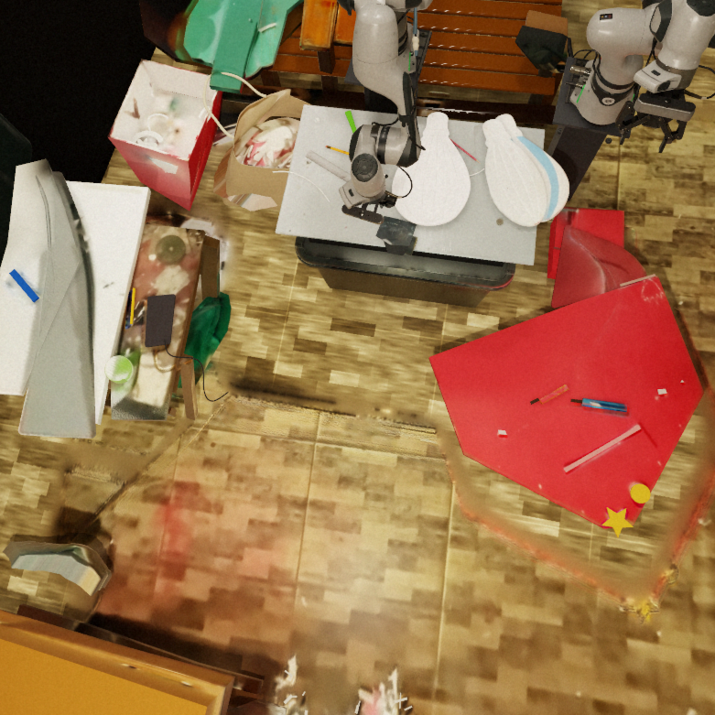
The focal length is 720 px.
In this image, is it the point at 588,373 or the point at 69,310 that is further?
the point at 588,373

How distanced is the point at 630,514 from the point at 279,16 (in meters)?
2.140

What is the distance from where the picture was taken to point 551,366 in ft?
8.286

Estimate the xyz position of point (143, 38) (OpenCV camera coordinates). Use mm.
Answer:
(-934, -1392, 3041)

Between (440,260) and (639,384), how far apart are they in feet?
2.670

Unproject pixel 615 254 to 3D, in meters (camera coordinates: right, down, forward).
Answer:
(0.926, -0.371, 2.630)

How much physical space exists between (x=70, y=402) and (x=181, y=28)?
1.493 metres

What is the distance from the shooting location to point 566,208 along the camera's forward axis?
8.829 ft

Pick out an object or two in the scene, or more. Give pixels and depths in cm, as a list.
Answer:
- black tub [471,277]: 230.9 cm
- red sheet [576,352]: 253.4 cm

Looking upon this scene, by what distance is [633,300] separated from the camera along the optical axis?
2.566m

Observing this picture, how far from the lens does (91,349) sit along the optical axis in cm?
221.6

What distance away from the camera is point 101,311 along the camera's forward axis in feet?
7.363

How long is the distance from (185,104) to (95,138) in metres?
0.471

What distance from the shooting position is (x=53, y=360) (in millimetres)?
2194

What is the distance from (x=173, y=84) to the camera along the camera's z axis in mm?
2712

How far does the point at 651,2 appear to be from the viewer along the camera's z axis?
183.2 cm

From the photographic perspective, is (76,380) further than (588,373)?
No
